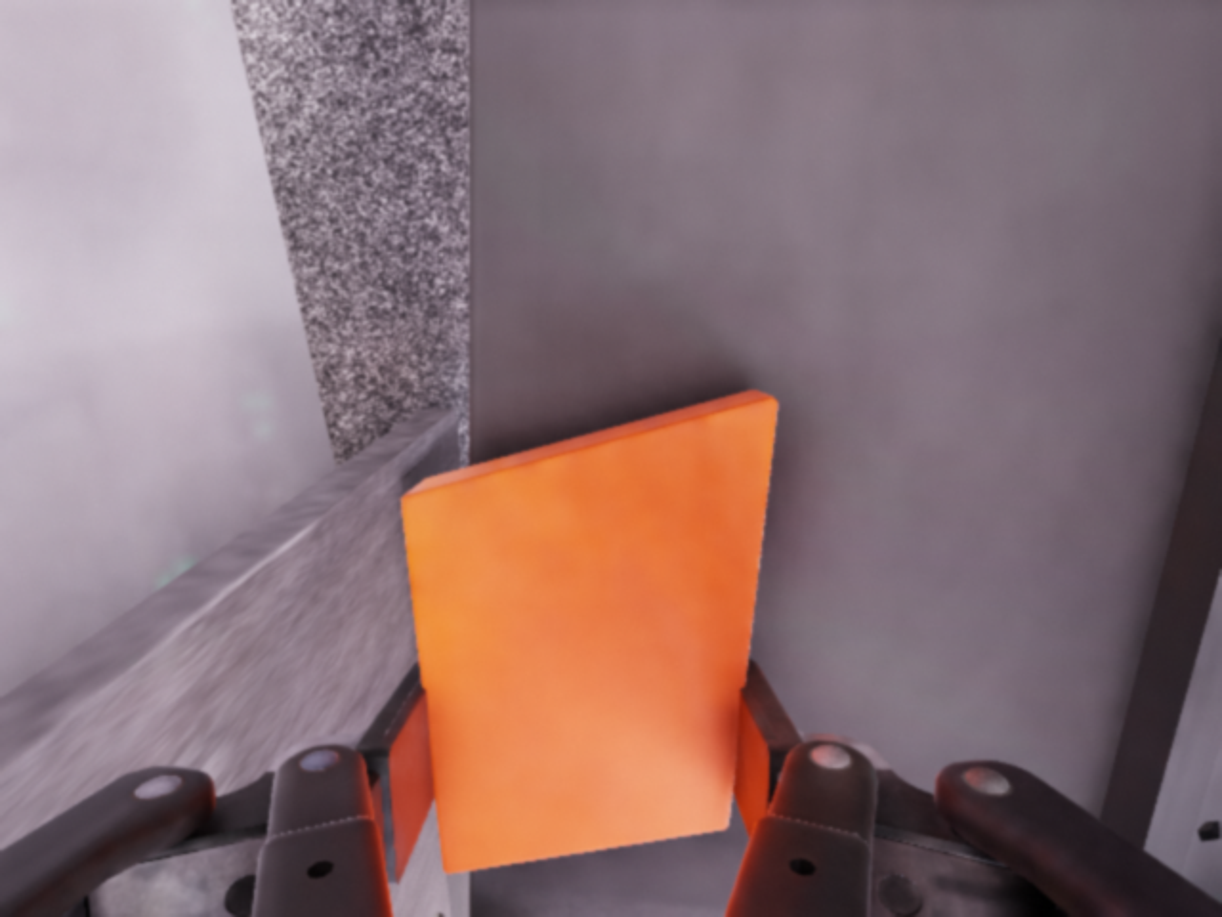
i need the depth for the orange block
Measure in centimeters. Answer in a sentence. The orange block sits 11.6 centimeters from the camera.
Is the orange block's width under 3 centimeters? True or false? false
